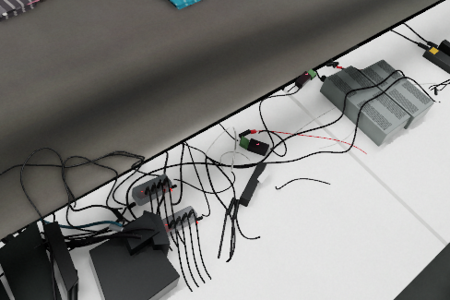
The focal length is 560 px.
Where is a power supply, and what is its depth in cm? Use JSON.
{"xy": [412, 102], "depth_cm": 163.8}
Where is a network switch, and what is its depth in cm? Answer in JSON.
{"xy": [27, 264], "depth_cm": 108.6}
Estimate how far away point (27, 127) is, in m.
1.324
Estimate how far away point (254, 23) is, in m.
1.765
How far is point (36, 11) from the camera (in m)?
1.568
